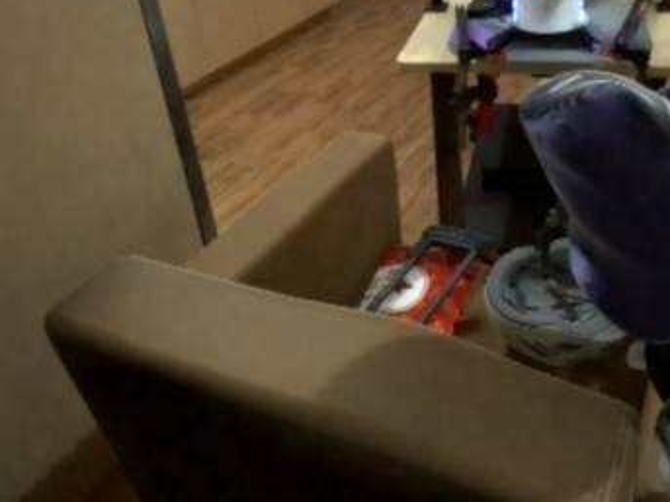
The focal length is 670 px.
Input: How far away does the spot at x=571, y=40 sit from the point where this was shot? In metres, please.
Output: 1.41
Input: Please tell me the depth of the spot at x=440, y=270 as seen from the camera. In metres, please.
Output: 1.25
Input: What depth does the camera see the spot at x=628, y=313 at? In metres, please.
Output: 0.46
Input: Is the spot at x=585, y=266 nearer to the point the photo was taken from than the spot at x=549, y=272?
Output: yes
